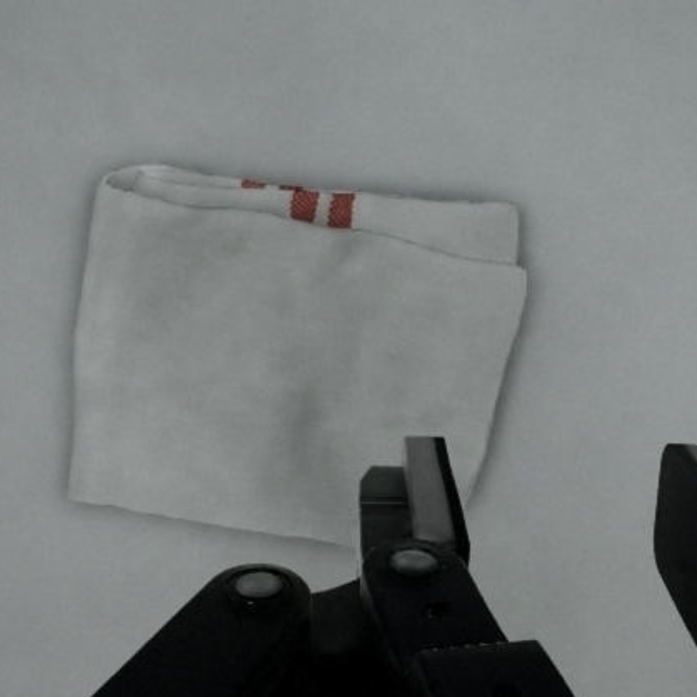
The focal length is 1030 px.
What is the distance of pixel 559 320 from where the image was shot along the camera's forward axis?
424 mm

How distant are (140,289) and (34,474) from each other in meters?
0.10

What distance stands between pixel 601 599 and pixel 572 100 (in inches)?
9.13

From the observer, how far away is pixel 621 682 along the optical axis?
1.652ft

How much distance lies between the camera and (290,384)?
41.5 centimetres

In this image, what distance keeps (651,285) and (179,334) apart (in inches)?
7.56

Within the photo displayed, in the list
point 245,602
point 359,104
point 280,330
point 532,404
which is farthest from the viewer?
point 532,404

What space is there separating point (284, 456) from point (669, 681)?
0.23 metres

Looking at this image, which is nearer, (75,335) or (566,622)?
(75,335)

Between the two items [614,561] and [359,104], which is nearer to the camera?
[359,104]

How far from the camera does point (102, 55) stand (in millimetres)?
364

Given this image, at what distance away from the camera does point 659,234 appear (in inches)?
16.25

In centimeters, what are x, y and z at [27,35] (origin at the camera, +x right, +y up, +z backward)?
(-11.5, 11.2, -35.9)

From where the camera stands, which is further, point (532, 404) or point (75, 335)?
point (532, 404)

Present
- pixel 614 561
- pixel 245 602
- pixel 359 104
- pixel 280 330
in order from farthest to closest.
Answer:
pixel 614 561 → pixel 280 330 → pixel 359 104 → pixel 245 602

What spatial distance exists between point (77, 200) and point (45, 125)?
0.099 ft

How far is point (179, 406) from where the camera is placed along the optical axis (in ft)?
1.36

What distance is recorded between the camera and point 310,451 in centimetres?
42.9

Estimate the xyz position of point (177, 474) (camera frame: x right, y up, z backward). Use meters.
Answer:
(-0.071, -0.052, -0.426)

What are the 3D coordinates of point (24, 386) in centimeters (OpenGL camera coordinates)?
(-13.1, -1.5, -41.3)

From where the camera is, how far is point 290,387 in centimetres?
41.6

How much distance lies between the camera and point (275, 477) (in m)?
0.43

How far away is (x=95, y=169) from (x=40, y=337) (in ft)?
0.24
